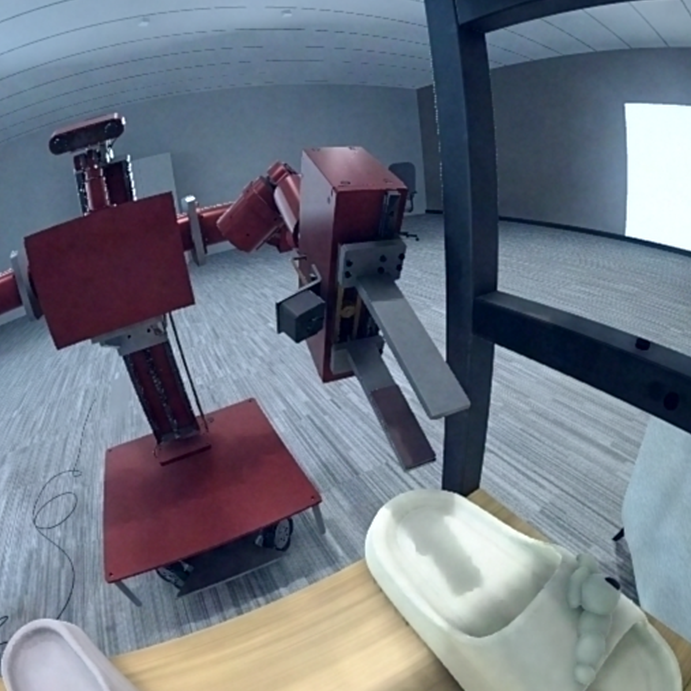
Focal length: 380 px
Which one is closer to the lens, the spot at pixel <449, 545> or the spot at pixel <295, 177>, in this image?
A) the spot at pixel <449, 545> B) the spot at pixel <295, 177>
A
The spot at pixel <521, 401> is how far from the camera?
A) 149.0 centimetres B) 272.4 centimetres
A
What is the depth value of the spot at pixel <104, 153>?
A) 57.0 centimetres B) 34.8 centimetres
A
